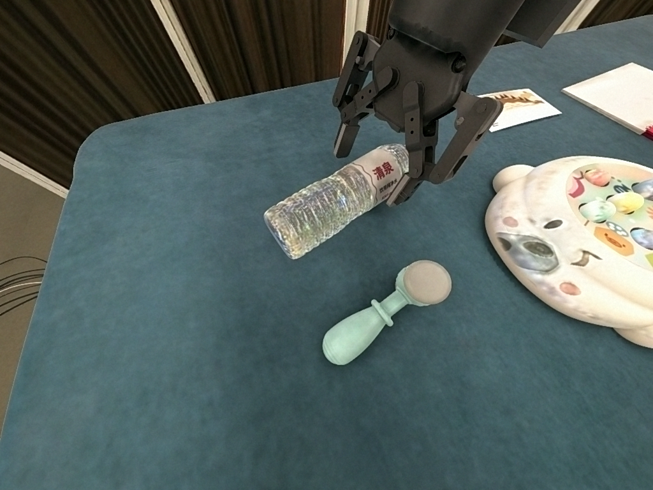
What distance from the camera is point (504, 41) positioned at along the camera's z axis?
0.743 meters

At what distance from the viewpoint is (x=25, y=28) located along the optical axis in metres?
0.381

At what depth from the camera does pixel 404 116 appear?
0.162m

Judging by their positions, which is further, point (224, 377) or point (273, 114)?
point (273, 114)

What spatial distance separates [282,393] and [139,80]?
2.853 ft

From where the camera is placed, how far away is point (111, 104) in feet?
1.722

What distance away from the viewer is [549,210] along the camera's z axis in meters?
0.205

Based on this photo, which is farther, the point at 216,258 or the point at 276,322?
the point at 216,258

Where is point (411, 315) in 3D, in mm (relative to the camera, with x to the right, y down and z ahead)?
(91, 75, 206)

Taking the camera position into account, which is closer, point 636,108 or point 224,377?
point 224,377

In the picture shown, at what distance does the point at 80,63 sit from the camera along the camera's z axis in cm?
45.5

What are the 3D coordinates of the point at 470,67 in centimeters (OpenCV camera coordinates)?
(9.5, -11.7, 12.8)

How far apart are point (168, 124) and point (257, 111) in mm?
158

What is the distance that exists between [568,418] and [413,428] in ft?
0.447

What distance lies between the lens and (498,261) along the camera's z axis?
230 mm

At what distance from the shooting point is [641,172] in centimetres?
22.0

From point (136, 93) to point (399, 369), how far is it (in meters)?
0.914
